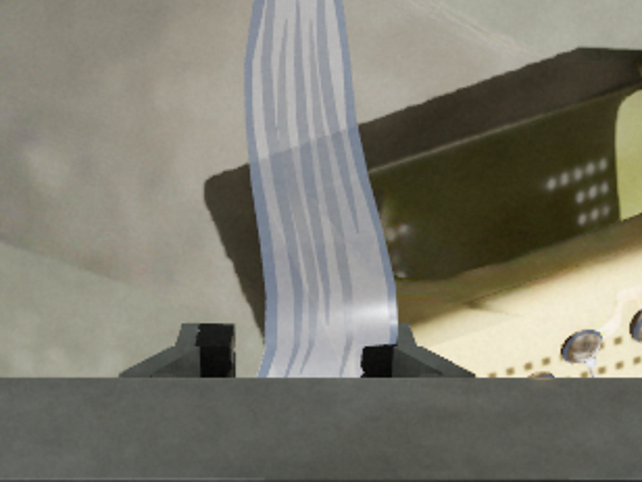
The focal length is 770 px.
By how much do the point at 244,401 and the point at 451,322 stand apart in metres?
0.294

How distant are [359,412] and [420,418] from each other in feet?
0.039

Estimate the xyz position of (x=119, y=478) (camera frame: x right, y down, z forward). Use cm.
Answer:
(-3.5, 4.1, 13.1)

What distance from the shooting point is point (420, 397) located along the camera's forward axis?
158mm

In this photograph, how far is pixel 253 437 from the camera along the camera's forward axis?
0.471 ft

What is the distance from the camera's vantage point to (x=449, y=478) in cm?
13.3

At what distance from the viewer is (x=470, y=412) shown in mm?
153

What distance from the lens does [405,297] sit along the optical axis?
0.457m

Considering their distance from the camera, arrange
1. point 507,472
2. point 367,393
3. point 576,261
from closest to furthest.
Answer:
point 507,472
point 367,393
point 576,261

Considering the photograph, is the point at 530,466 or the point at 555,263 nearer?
the point at 530,466

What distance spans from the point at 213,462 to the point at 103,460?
0.020 meters

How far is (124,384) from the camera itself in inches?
6.30

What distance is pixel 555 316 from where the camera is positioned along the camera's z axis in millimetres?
440

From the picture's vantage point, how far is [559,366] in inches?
18.10

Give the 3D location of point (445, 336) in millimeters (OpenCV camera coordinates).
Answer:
(70, 54, 435)

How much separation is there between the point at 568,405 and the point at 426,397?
28 mm

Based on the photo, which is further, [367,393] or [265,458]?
[367,393]
